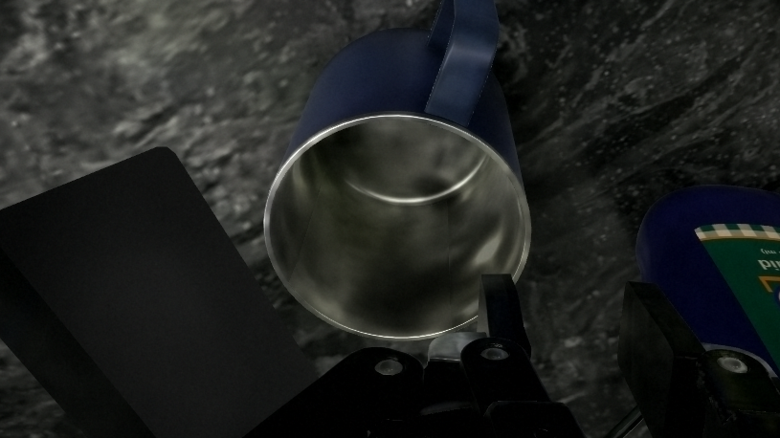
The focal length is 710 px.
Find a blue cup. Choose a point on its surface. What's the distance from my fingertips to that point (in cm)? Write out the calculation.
Where the fingertips would meet: at (563, 315), depth ≈ 17.0 cm
Blue cup: at (420, 180), depth ≈ 32.5 cm
Ahead = object depth - fingertip depth = 32.5 - 17.0 = 15.5 cm
Right of the fingertips ≈ -3.5 cm
Down from the fingertips ≈ -3.0 cm
Total distance = sqrt(ahead^2 + right^2 + down^2) = sqrt(15.5^2 + (-3.5)^2 + (-3.0)^2) = 16.2 cm
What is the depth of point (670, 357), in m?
0.134
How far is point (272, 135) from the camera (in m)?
0.323
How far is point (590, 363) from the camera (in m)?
0.382
